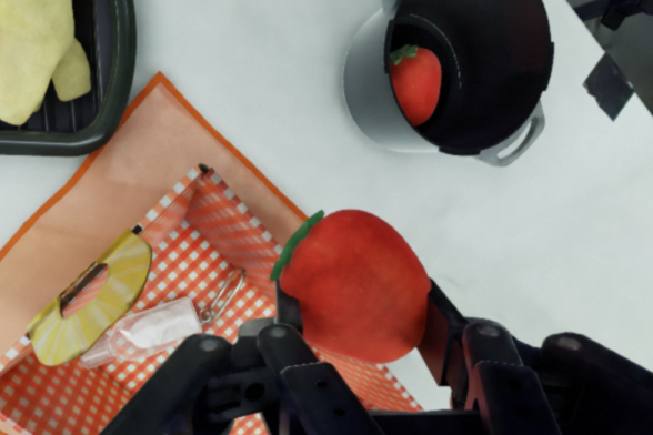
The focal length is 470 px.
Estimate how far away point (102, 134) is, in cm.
29.8
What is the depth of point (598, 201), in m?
0.44
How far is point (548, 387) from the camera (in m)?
0.12
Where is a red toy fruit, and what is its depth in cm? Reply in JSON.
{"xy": [381, 285], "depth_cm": 14.4}
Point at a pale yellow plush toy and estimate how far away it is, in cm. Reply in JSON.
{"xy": [24, 11], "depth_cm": 24.4}
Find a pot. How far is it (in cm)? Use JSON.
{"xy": [471, 42], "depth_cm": 35.2}
